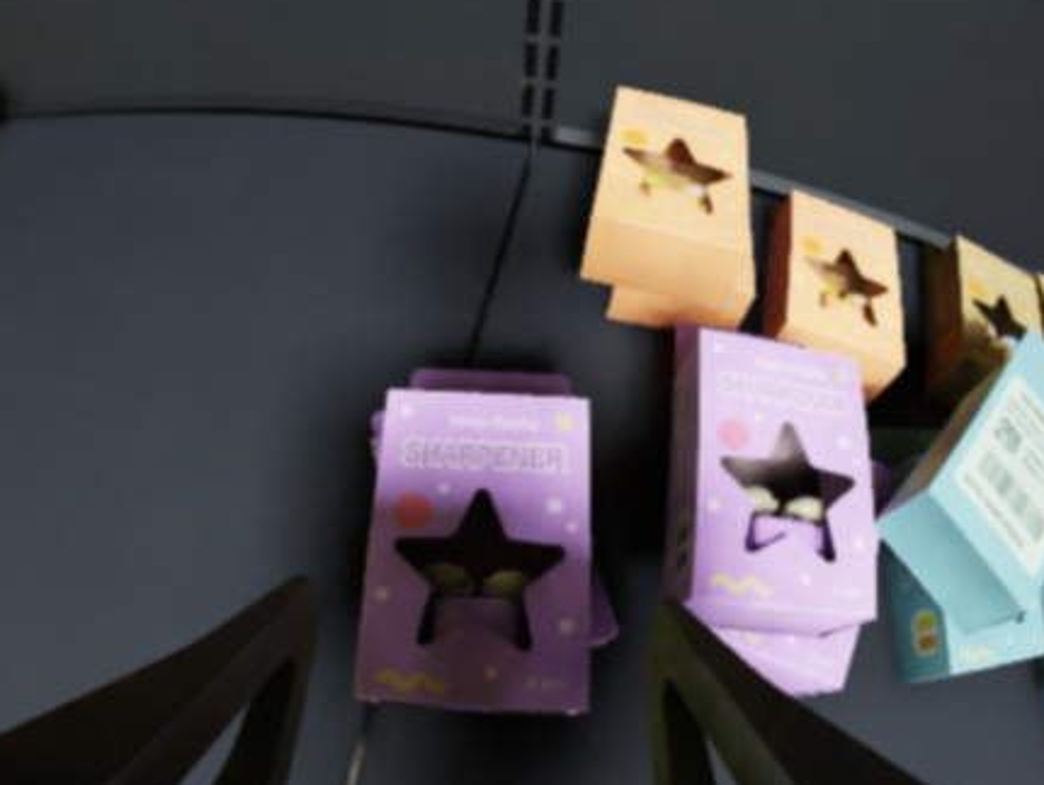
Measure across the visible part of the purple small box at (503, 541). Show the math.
True size ~ 5.1 cm
Edge pixels: (369, 535), (589, 545)
Size in pixels = sqrt((589 - 369)**2 + (545 - 535)**2) = 220 px
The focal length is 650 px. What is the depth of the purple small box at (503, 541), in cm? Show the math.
Depth = focal length * true size / size in pixels = 650 * 5.1 / 220 = 15.1 cm
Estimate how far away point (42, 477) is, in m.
0.220
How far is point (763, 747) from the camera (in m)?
0.064
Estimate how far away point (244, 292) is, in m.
0.254
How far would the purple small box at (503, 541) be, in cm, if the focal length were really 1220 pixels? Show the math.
Depth = focal length * true size / size in pixels = 1220 * 5.1 / 220 = 28.3 cm
